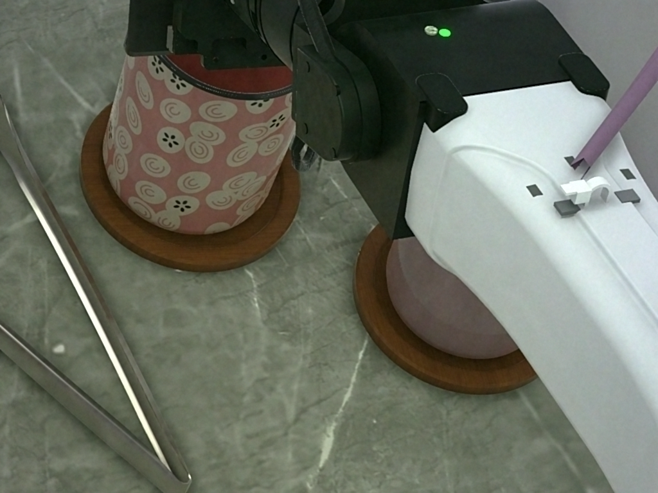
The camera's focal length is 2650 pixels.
Question: What distance is pixel (383, 219) from the camera at?
Answer: 0.87 metres

Question: depth from camera for pixel (173, 212)
Answer: 1.25 metres

Question: Depth to pixel (270, 492), please.
Answer: 1.20 metres

